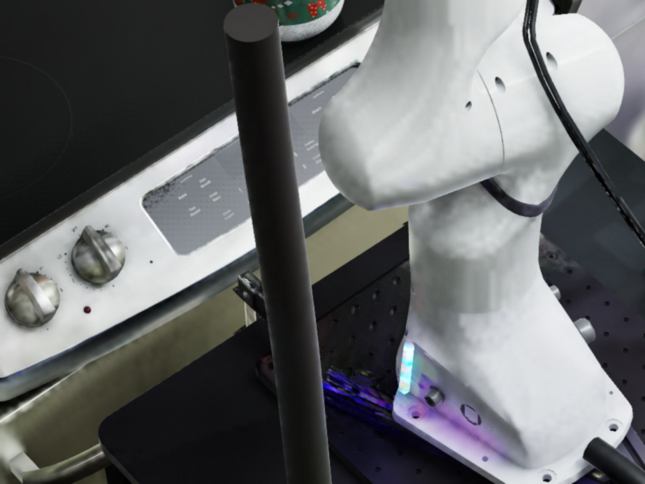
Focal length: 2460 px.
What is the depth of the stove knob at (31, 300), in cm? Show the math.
True span ≈ 5.2 cm
Edges: (20, 323), (44, 275)
Span in pixels = √((44 − 20)² + (323 − 275)²) = 54 px
Distance = focal length × true span / span in pixels = 2460 × 5.2 / 54 = 236.9 cm
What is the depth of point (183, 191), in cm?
243.8
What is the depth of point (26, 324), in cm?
232.7
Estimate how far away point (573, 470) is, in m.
2.122
